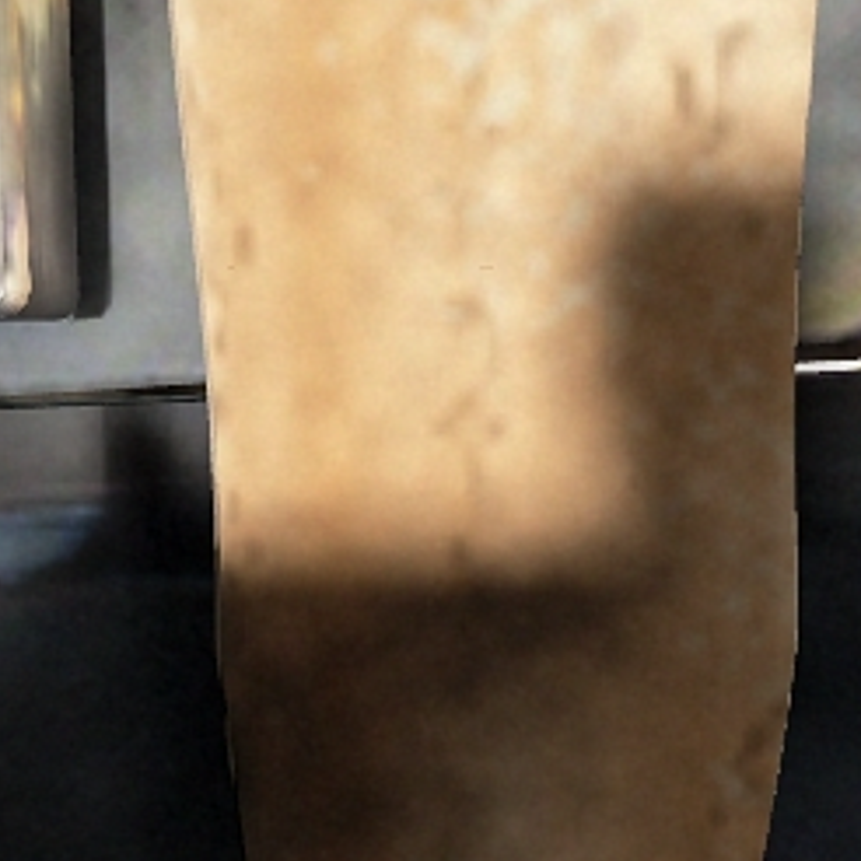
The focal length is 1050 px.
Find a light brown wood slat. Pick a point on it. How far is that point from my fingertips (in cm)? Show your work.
Where the fingertips would meet: pixel (436, 570), depth ≈ 7.1 cm
Light brown wood slat: pixel (498, 610), depth ≈ 10.8 cm
Ahead = object depth - fingertip depth = 10.8 - 7.1 = 3.7 cm
Right of the fingertips ≈ 0.7 cm
Down from the fingertips ≈ 0.9 cm
Total distance = sqrt(ahead^2 + right^2 + down^2) = sqrt(3.7^2 + 0.7^2 + 0.9^2) = 3.9 cm
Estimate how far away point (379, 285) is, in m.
0.10
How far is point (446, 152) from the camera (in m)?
0.10
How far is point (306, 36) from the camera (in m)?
0.10
